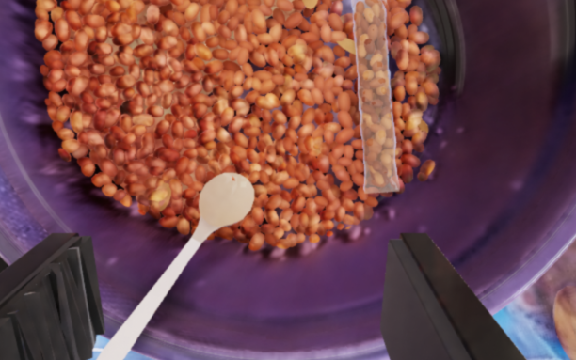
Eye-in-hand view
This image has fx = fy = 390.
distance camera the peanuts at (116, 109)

243 mm

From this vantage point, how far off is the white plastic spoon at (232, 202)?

254 mm

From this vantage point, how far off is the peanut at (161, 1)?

243 mm

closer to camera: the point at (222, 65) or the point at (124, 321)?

The point at (124, 321)

